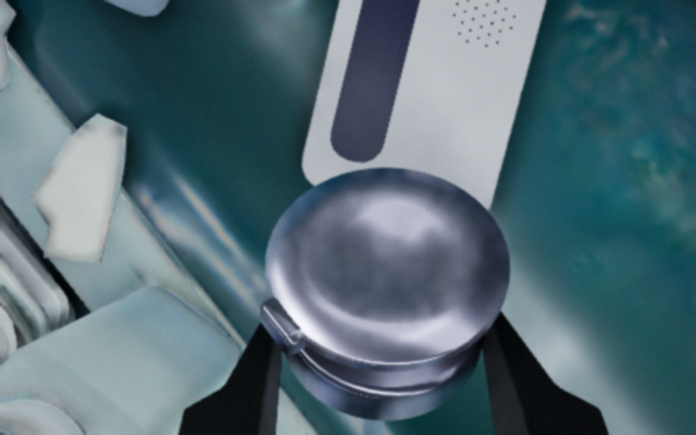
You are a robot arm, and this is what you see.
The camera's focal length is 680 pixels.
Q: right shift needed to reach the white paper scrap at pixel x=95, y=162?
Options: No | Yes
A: No
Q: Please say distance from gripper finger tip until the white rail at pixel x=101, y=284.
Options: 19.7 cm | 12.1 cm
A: 19.7 cm
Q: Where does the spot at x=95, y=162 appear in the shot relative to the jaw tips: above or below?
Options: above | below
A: above
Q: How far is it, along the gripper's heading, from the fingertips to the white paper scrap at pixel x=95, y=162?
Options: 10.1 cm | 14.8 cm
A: 14.8 cm
